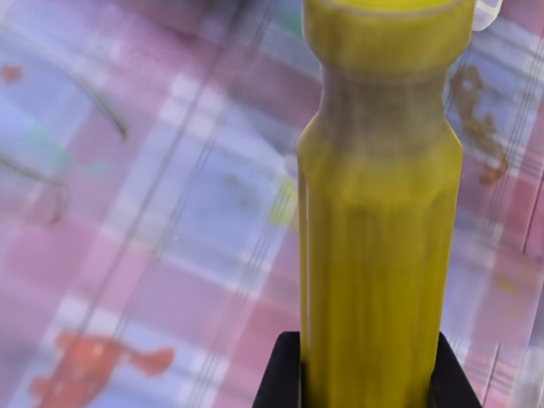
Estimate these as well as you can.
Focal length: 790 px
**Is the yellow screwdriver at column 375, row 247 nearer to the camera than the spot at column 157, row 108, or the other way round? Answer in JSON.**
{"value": "yellow screwdriver at column 375, row 247"}

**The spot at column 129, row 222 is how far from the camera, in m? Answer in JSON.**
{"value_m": 0.342}

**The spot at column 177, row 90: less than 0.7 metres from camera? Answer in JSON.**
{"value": true}

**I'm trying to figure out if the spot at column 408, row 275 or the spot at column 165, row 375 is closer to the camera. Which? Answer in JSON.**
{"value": "spot at column 408, row 275"}

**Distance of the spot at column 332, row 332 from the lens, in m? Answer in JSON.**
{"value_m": 0.101}

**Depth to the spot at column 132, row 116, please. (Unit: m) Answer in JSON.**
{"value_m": 0.353}

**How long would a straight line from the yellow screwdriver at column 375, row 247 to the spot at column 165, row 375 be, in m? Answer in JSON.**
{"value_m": 0.257}

